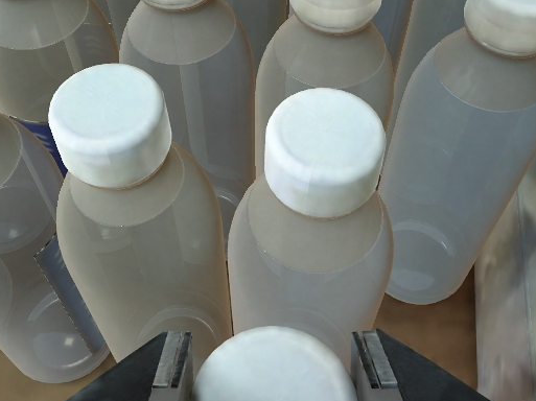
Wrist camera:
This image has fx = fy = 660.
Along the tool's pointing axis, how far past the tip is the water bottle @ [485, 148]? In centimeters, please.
11.0
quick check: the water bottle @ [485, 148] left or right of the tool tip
right
